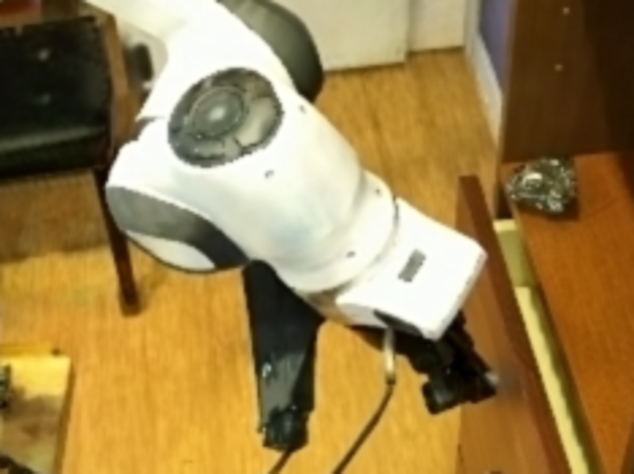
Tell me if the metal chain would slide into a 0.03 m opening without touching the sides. no
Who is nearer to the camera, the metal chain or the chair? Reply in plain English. Weighing the metal chain against the chair for camera distance, the nearer is the metal chain.
